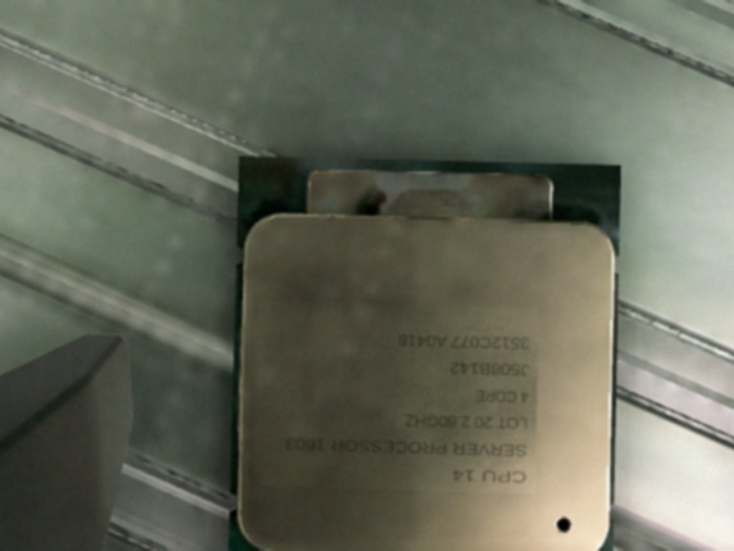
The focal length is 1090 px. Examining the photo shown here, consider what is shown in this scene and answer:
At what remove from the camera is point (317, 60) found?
0.131 m

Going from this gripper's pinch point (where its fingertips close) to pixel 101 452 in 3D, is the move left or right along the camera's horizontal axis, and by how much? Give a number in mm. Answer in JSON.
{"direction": "left", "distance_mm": 31}

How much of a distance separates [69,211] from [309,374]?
1.39 inches

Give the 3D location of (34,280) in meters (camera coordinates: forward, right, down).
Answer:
(0.130, -0.040, 0.001)

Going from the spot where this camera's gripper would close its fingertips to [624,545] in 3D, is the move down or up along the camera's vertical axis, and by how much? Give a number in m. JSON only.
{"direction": "down", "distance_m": 0.020}

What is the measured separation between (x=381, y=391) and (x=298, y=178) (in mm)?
27

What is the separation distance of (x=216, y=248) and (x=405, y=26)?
0.115 feet

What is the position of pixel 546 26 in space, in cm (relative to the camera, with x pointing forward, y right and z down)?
(13.1, 2.2, -3.0)

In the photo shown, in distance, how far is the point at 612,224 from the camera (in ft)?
0.422

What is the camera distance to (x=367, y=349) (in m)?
0.124

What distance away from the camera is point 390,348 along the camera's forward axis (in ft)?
0.407

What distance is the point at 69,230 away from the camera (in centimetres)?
13.0

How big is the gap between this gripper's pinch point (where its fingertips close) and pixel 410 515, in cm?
2.0

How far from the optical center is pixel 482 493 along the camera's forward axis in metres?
0.124

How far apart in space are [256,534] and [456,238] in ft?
0.134

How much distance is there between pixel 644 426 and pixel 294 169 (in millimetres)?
52

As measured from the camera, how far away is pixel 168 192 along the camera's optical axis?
0.131 metres

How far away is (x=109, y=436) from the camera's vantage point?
0.333 ft

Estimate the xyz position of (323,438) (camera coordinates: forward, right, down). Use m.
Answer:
(0.124, -0.005, 0.019)

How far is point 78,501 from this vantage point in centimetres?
9.3

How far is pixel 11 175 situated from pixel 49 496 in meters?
0.055

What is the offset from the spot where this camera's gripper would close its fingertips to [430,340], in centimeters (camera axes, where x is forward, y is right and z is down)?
(1.3, 0.0, -0.5)
